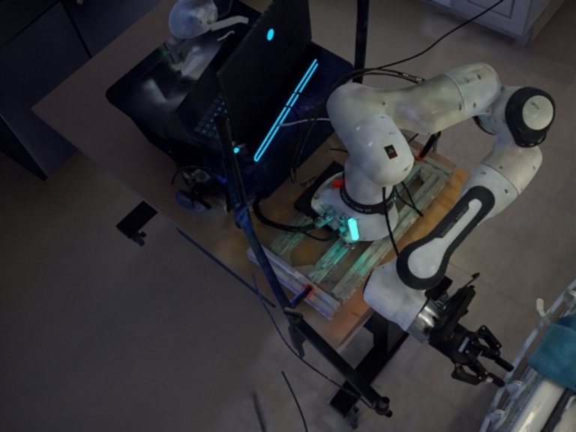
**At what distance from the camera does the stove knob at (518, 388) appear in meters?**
1.38 metres

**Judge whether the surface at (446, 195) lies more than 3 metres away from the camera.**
nope

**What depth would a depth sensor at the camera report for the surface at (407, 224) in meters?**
1.67 metres

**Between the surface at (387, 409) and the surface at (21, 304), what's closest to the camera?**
the surface at (387, 409)

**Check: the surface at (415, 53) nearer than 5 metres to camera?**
yep

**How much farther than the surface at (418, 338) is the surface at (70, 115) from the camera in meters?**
0.61 metres

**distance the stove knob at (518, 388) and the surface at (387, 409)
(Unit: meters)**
0.47 metres

